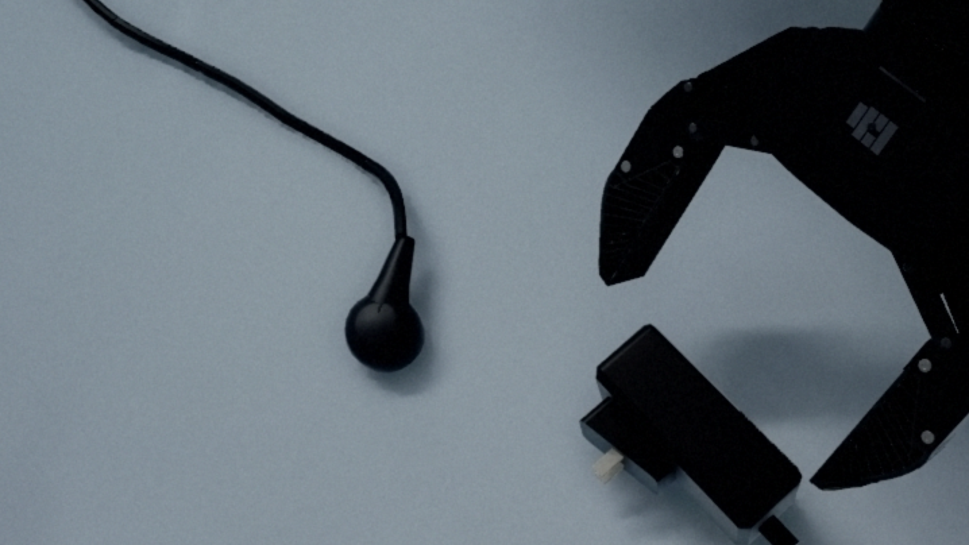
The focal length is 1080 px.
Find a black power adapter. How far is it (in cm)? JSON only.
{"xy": [694, 424], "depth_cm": 41.6}
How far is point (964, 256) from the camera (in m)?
0.344
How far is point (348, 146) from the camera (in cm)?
53.7
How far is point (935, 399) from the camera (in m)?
0.353
